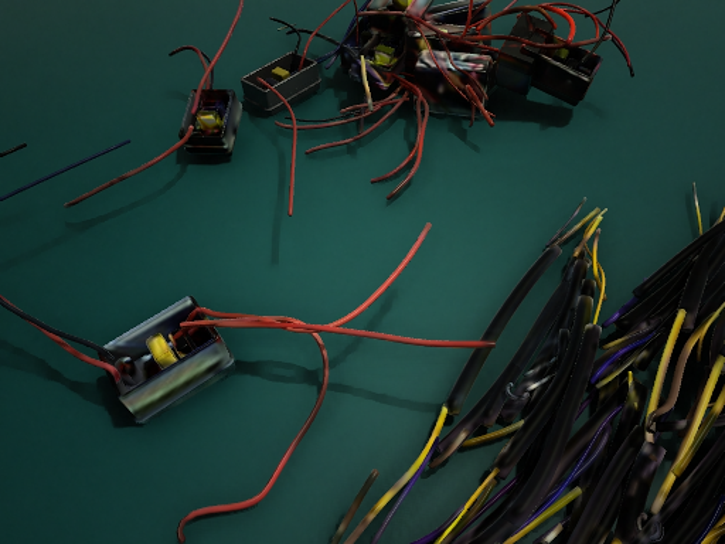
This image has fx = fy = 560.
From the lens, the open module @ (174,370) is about 19.5 cm away.
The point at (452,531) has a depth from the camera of 15.8 cm.
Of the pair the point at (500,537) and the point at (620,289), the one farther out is the point at (620,289).
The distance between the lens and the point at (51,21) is 48.5 cm.
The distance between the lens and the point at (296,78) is 34.7 cm.
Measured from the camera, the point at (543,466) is 16.4 cm away.
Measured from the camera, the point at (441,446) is 17.9 cm away.
